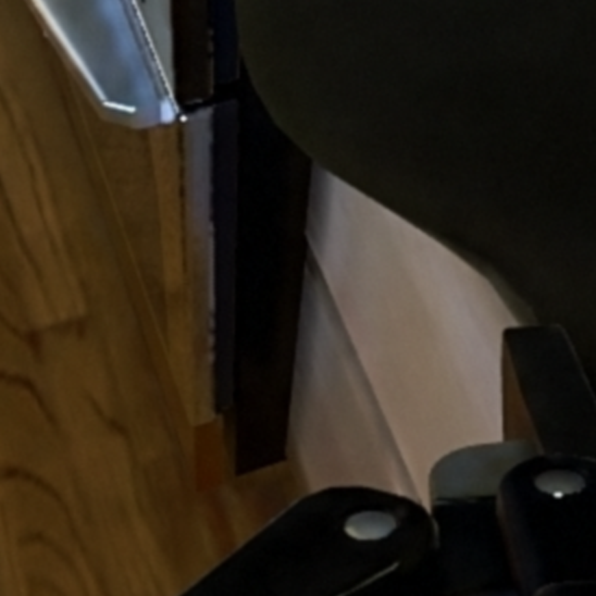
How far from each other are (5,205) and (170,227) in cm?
54.9

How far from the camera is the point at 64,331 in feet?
4.189

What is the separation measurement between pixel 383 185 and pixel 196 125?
51.4 centimetres

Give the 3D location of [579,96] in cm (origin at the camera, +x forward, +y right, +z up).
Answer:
(21.7, 4.7, 3.3)

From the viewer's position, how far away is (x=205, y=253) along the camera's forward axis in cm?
82.5

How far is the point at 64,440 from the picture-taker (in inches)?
48.21

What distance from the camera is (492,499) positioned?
13.2 cm

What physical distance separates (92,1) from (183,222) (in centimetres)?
13.8

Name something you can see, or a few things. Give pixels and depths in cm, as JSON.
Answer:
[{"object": "black spatula", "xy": [551, 105], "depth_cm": 21.5}]

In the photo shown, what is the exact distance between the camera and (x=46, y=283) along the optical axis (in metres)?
1.301

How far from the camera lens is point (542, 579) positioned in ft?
0.356

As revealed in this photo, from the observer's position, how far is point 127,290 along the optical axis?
4.269 feet

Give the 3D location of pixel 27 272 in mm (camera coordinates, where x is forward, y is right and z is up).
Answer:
(1305, -259, 25)

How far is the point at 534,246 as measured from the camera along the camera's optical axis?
0.190 metres
